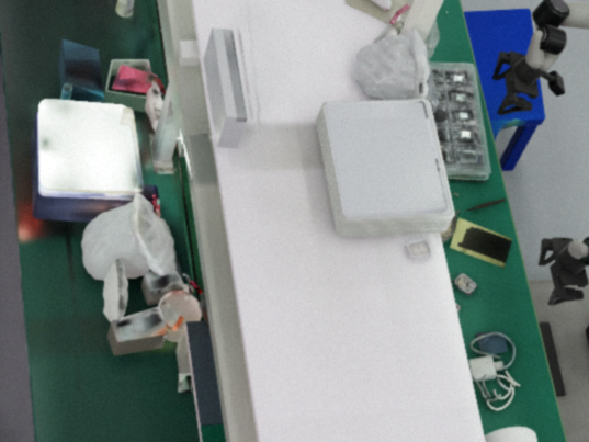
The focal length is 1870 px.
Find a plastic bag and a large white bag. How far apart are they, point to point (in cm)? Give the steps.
Plastic bag: pixel (395, 57), depth: about 371.1 cm
Large white bag: pixel (106, 241), depth: about 376.1 cm
Gap in the image plane: about 68.8 cm
Depth gap = 376.1 - 371.1 = 5.0 cm
Distance = sqrt(gap in the image plane^2 + depth gap^2) = sqrt(68.8^2 + 5.0^2) = 69.0 cm
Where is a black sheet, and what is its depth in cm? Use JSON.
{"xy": [499, 248], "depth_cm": 412.6}
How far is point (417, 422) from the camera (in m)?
3.38
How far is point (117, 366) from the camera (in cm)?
374.9
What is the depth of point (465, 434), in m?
3.40
